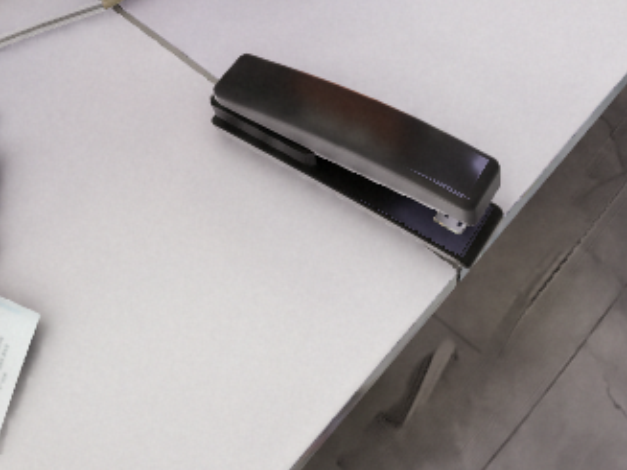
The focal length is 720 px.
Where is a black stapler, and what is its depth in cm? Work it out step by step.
Pixel: (263, 110)
Endpoints: (226, 72), (500, 224)
Apparent size = √((500 - 226)² + (224 - 72)²) = 313 px
True size ≈ 15.3 cm
Depth = focal length · true size / apparent size = 720 · 15.3 / 313 = 35.2 cm
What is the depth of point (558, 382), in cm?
117.4
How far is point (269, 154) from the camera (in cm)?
35.4
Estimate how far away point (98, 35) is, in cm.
39.2
